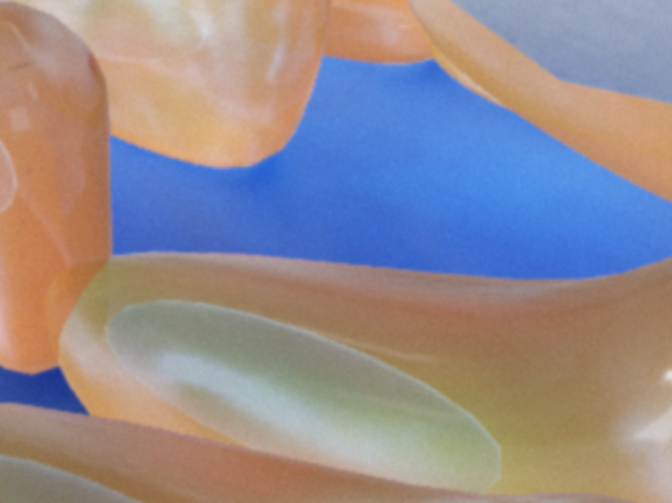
**Question:** From where this photo was taken, how far away is the point at 593,5? [centimeters] A rough figure will do.
**Answer:** approximately 8 centimeters

**Question:** Tell me which of the point at 456,80 and the point at 610,207 is more distant from the lens.
**Answer:** the point at 456,80

**Question:** Which is closer to where the photo was taken from, the point at 389,113 or the point at 362,216?
**Answer:** the point at 362,216

